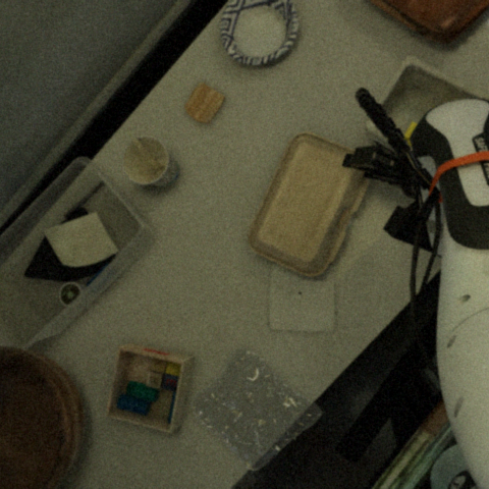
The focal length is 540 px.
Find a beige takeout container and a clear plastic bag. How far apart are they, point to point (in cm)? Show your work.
Beige takeout container: at (316, 227), depth ≈ 95.2 cm
Clear plastic bag: at (246, 423), depth ≈ 100.0 cm
Offset in the image plane ≈ 38.0 cm
Depth offset = 100.0 - 95.2 = 4.8 cm
Straight-line distance = √(offset in the image plane² + depth offset²) = √(38.0² + 4.8²) = 38.3 cm
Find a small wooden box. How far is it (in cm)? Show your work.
Pixel: (125, 369)
Opposite edges: (142, 425), (157, 348)
Size in the image = √((157 - 142)² + (425 - 348)²) = 78 px
Physical size ≈ 14.3 cm
Depth = focal length · physical size / size in the image = 540 · 14.3 / 78 = 99.0 cm
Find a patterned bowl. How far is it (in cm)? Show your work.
Pixel: (254, 22)
Opposite edges: (220, 32), (297, 32)
Size in the image = 297 - 220 = 77 px
Physical size ≈ 14.8 cm
Depth = focal length · physical size / size in the image = 540 · 14.8 / 77 = 103.8 cm
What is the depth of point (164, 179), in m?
1.01
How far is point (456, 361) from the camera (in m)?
0.36
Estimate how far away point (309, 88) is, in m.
1.04
